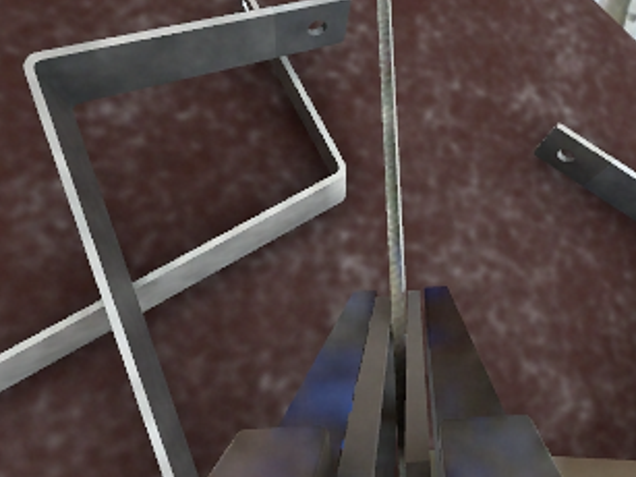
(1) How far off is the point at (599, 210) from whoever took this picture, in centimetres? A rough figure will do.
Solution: The camera is 14 cm from the point at (599, 210).
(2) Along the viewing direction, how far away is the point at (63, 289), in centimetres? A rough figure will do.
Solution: Its depth is about 14 cm.
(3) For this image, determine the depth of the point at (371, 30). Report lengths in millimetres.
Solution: Somewhere near 163 mm.
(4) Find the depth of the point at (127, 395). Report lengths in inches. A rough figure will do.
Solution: I'd estimate 5 in.
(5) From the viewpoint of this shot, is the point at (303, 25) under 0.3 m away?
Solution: Yes.
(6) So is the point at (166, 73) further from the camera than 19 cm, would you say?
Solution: No.
